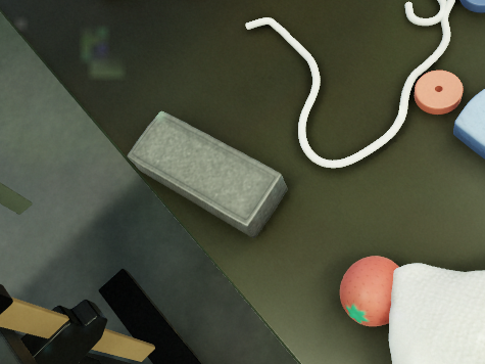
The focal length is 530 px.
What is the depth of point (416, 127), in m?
0.431
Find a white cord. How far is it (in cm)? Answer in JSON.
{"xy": [428, 63], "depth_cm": 44.0}
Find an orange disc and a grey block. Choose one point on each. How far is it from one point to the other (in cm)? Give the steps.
Orange disc: pixel (431, 96), depth ≈ 42.7 cm
Grey block: pixel (182, 164), depth ≈ 43.0 cm
Offset across the image ≈ 20.7 cm
Depth offset = 43.0 - 42.7 = 0.3 cm
Straight-line distance = √(offset across the image² + depth offset²) = √(20.7² + 0.3²) = 20.7 cm
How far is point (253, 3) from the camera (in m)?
0.521
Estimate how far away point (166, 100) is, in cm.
49.6
